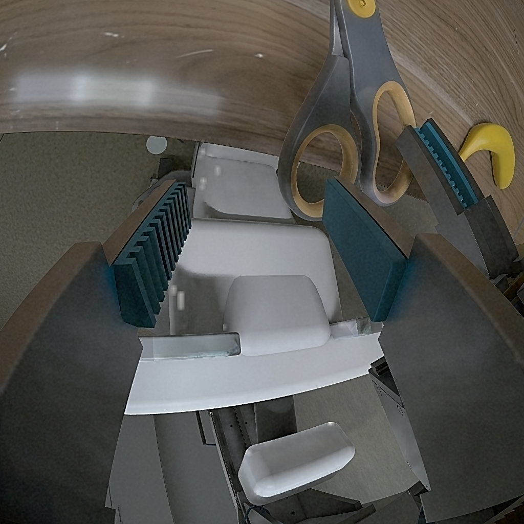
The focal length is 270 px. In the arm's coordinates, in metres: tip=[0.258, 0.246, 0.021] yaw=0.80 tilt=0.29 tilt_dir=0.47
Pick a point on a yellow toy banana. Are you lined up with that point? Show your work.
Yellow toy banana: pixel (494, 136)
Spot straight below the gripper: (211, 138)
Offset right in the picture ~ 0.295 m
Offset up in the picture ~ 0.024 m
Picture right, in the arm's axes = (cos(yaw), sin(yaw)) = (cos(0.80), sin(0.80)) = (0.697, 0.717)
Picture up, in the arm's axes = (-sin(yaw), cos(yaw)) = (-0.717, 0.697)
Move = offset right * picture right + offset up * picture up = 0.295 * (0.697, 0.717) + 0.024 * (-0.717, 0.697) = (0.188, 0.228) m
Goal = tip + move = (0.258, 0.246) + (0.188, 0.228) = (0.446, 0.474) m
Distance to move = sqrt(0.188**2 + 0.228**2) = 0.296 m
Lined up (within 0.02 m)? 0.296 >= 0.02, so no
